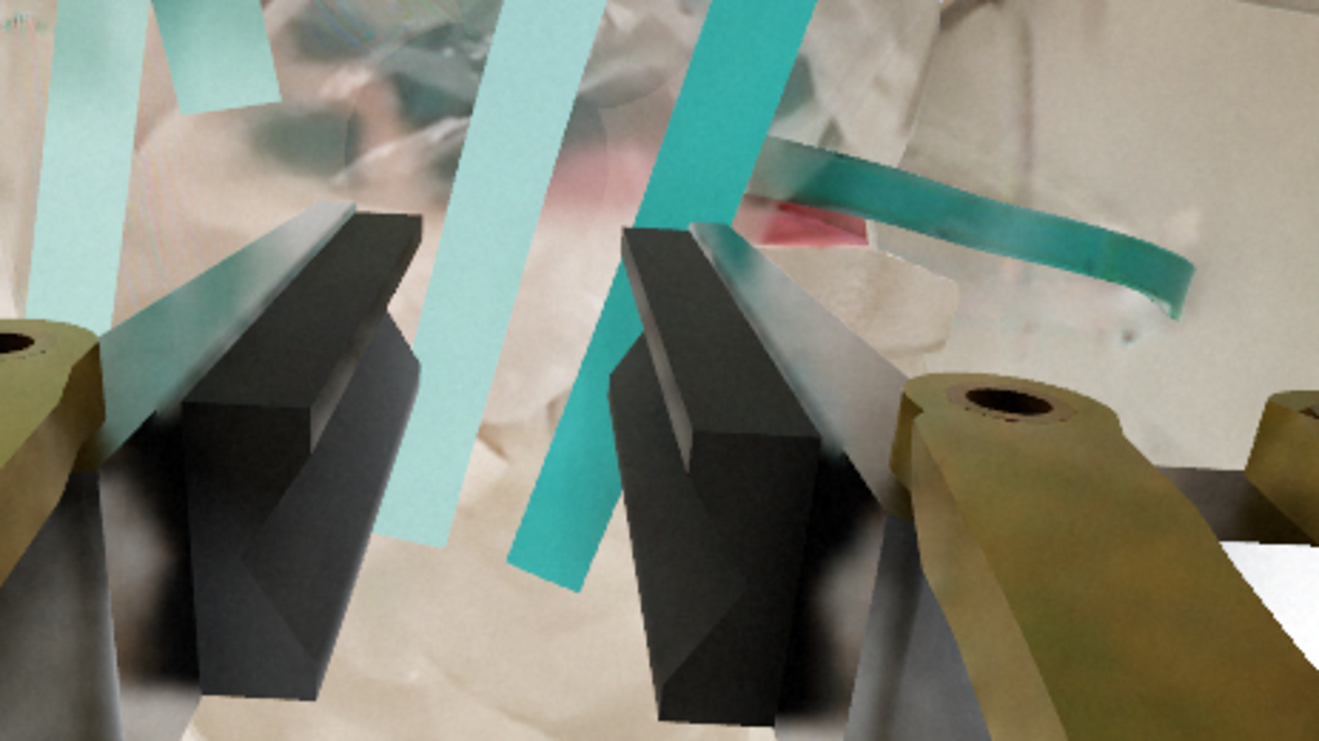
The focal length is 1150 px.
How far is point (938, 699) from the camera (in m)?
0.057
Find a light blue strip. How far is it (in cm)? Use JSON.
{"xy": [465, 289], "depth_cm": 19.3}
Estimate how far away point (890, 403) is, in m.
0.070
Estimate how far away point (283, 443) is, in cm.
6.8
